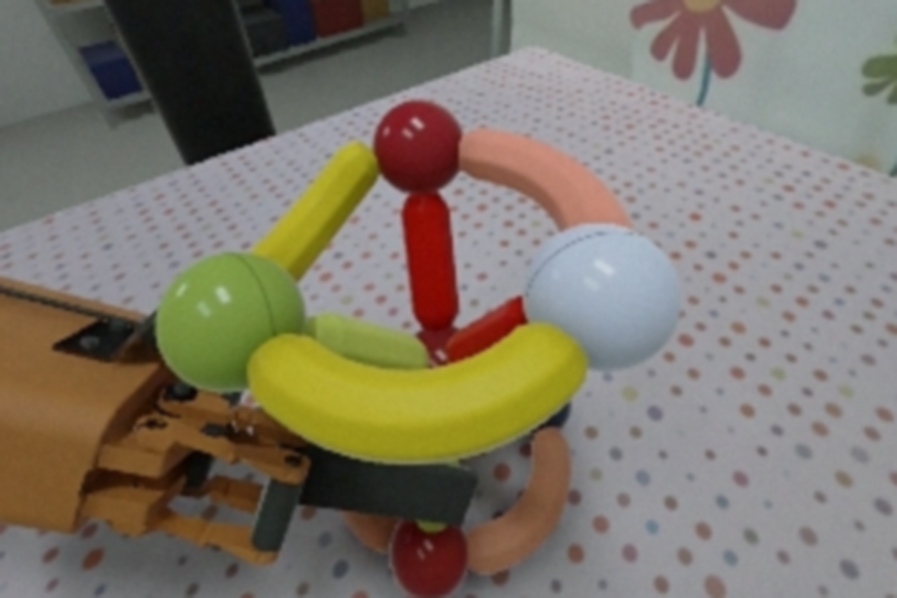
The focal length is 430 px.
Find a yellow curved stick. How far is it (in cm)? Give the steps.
Position in the image: (442, 410)
Edge pixels: (258, 403), (580, 388)
Span in the image = sqrt((580 - 258)^2 + (403 - 388)^2) = 322 px
True span: about 6.7 cm
Depth = focal length * true span / span in the image = 430 * 6.7 / 322 = 8.9 cm
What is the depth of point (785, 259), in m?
0.326
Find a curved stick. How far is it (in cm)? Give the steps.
Position in the image: (483, 541)
Edge pixels: (481, 574), (568, 445)
Span in the image = sqrt((568 - 481)^2 + (574 - 445)^2) = 156 px
True span: about 6.8 cm
Depth = focal length * true span / span in the image = 430 * 6.8 / 156 = 18.7 cm
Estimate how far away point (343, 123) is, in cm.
51.2
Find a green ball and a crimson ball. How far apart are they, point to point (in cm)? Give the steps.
Green ball: at (216, 335), depth: about 9.4 cm
Crimson ball: at (413, 570), depth: about 17.4 cm
Difference across the image: about 11.9 cm
Depth difference = 17.4 - 9.4 = 8.0 cm
Straight-line distance = sqrt(difference across the image^2 + depth difference^2) = sqrt(11.9^2 + 8.0^2) = 14.3 cm
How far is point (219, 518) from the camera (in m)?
0.220
